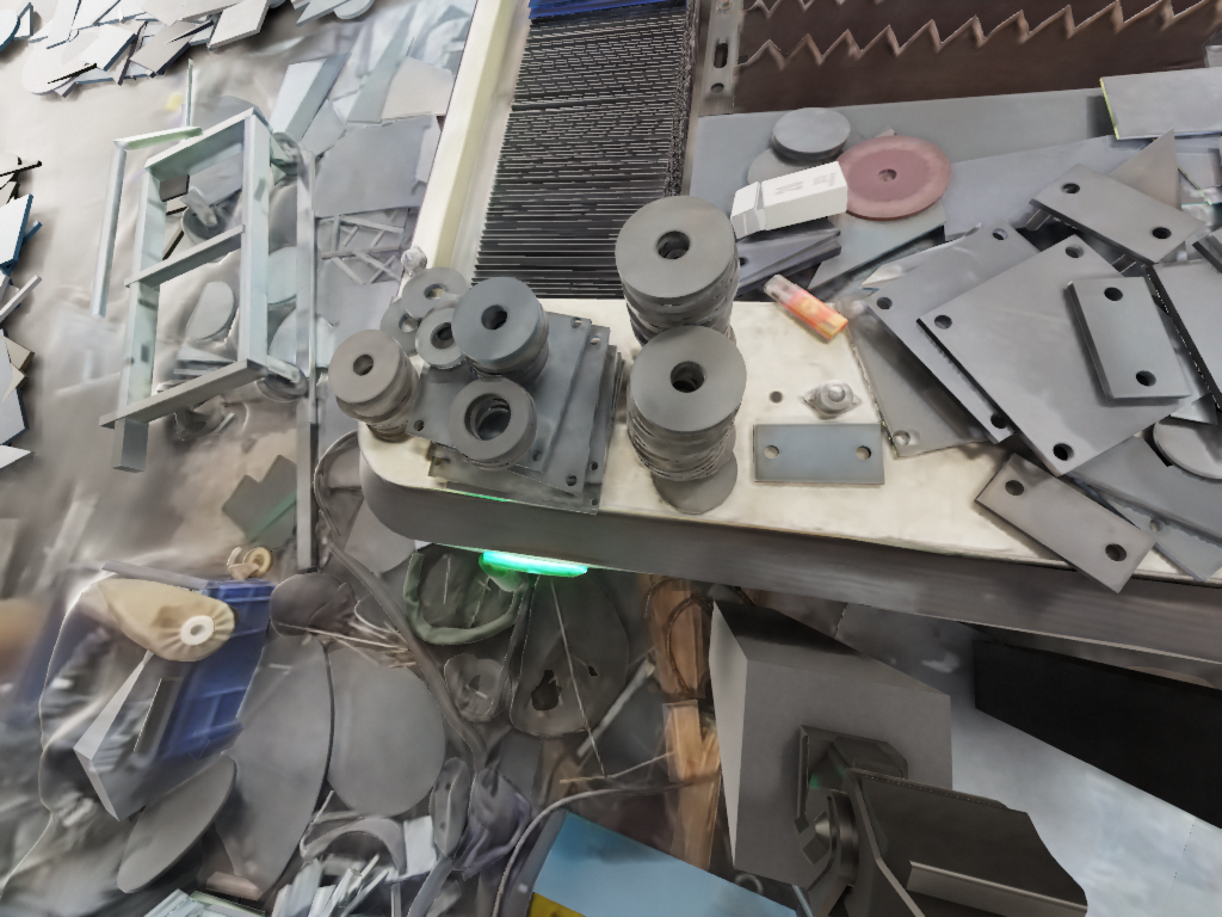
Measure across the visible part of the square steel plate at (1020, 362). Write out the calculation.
Physical size ≈ 15.6 cm
Opposite edges: (1013, 266), (1114, 445)
Size in the image = √((1114 - 1013)² + (445 - 266)²) = 206 px
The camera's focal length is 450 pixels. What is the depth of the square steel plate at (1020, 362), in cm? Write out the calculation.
Distance from the camera = focal length · physical size / size in the image = 450 · 15.6 / 206 = 34.1 cm
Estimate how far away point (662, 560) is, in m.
0.414
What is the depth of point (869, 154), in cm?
44.7
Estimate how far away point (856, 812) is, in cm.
20.3
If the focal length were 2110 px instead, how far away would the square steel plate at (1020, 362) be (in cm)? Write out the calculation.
Distance from the camera = focal length · physical size / size in the image = 2110 · 15.6 / 206 = 159.8 cm
